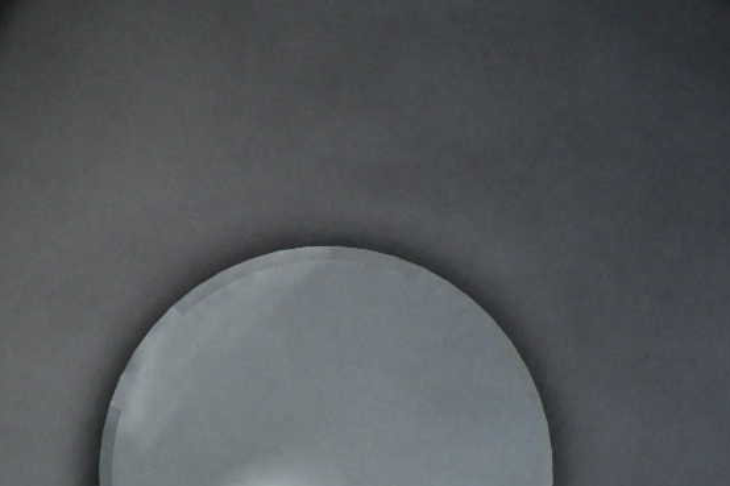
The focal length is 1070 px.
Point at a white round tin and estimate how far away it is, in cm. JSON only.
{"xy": [407, 464], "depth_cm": 14.8}
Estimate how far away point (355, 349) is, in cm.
14.8
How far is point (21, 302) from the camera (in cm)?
16.3
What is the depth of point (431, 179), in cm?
16.4
